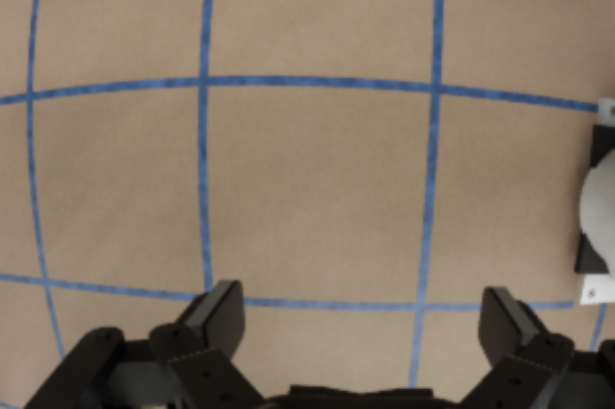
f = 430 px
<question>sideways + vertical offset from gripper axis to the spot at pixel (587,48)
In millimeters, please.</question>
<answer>right: 253 millimetres, then up: 154 millimetres</answer>
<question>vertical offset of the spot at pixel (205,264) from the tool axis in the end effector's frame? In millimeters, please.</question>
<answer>down: 93 millimetres</answer>
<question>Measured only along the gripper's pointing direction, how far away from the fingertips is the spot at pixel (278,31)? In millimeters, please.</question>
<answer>292 millimetres</answer>
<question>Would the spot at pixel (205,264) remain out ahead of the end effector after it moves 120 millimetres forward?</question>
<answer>yes</answer>
